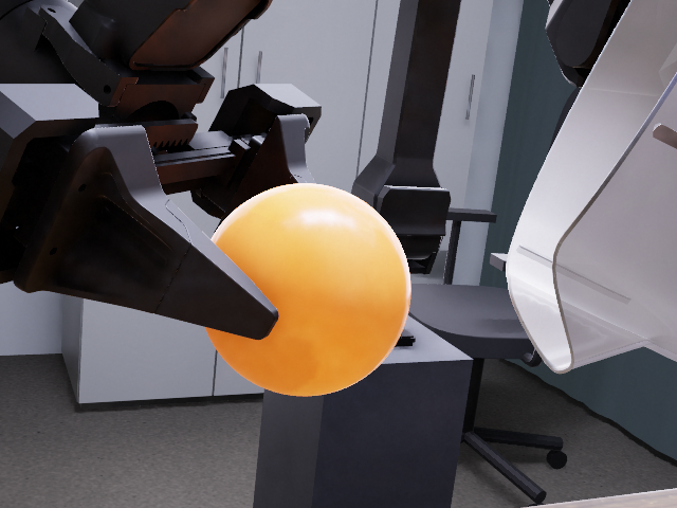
What's the z-distance of the orange sphere located at (318, 298) from the camera?
[A] 0.274 meters
[B] 1.015 meters
[C] 1.953 meters
[D] 0.528 meters
[A]
Please estimate how far the orange sphere located at (318, 298) lies from point (243, 170).
[A] 0.031 meters
[B] 0.112 meters
[C] 0.048 meters
[D] 0.073 meters
[B]
Report the depth value at point (243, 170).
[A] 0.369 meters
[B] 0.240 meters
[A]
Compared with point (358, 189), is point (91, 231) closer to the camera?
[A] No
[B] Yes
[B]
